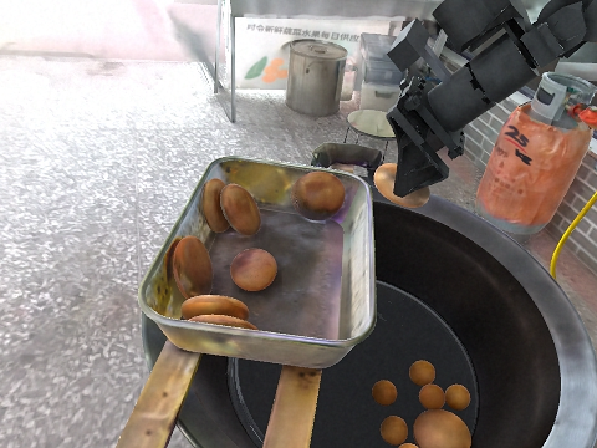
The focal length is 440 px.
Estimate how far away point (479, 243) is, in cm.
79.6
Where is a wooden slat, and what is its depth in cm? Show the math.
Location: (171, 367)
Edge pixels: (142, 392), (181, 411)
Size in the image = √((181 - 142)² + (411 - 392)²) = 43 px
True size ≈ 4.6 cm
Depth = focal length × true size / size in the image = 440 × 4.6 / 43 = 47.1 cm
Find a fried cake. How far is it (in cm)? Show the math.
Location: (319, 193)
Edge pixels: (291, 196), (345, 196)
Size in the image = 345 - 291 = 54 px
True size ≈ 8.5 cm
Depth = focal length × true size / size in the image = 440 × 8.5 / 54 = 69.3 cm
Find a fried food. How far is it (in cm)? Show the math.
Location: (251, 275)
Edge pixels: (233, 279), (274, 259)
Size in the image = √((274 - 233)² + (279 - 259)²) = 46 px
True size ≈ 6.2 cm
Depth = focal length × true size / size in the image = 440 × 6.2 / 46 = 59.3 cm
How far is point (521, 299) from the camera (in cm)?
72.2
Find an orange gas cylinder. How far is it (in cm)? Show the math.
Location: (531, 159)
Edge pixels: (500, 130), (575, 175)
Size in the image = √((575 - 500)² + (175 - 130)²) = 87 px
True size ≈ 33.2 cm
Depth = focal length × true size / size in the image = 440 × 33.2 / 87 = 167.9 cm
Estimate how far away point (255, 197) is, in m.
0.720
